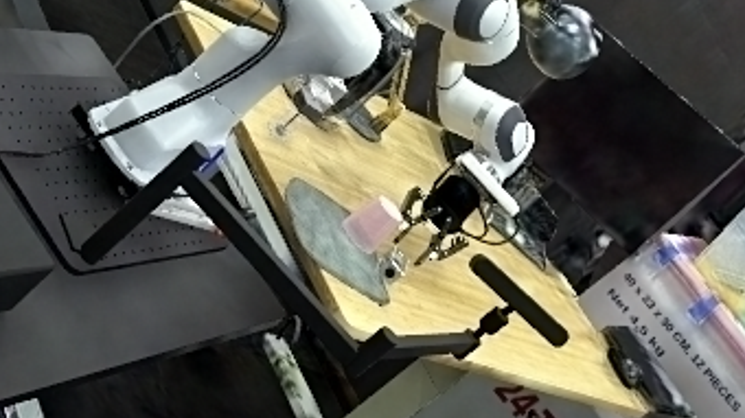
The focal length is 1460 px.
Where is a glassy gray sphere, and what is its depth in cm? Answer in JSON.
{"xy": [555, 47], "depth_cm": 281.1}
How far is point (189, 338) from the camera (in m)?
2.026
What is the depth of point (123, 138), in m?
2.097
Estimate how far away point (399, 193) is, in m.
2.863
